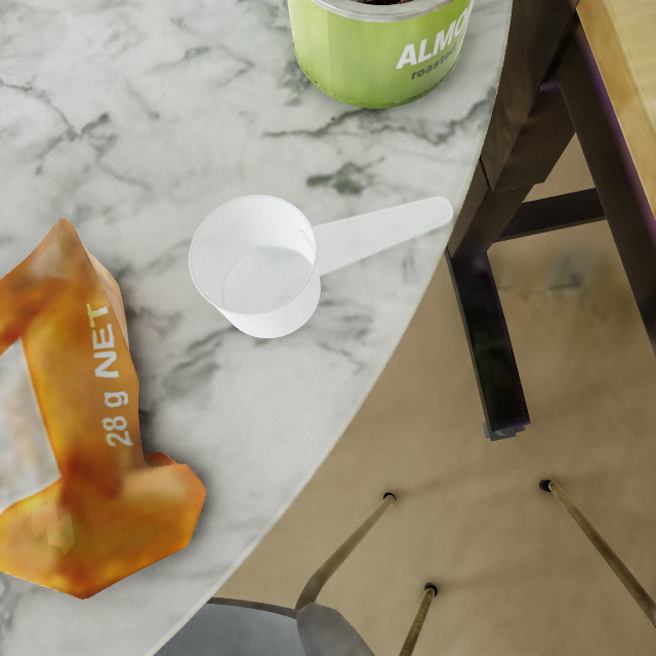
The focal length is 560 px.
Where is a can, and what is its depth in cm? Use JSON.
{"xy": [418, 51], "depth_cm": 23.3}
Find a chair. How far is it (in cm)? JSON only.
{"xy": [609, 554], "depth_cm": 66.8}
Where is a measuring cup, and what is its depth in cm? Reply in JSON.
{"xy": [274, 273], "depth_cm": 25.0}
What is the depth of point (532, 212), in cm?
86.4
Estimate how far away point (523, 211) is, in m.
0.86
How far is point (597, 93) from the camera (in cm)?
34.9
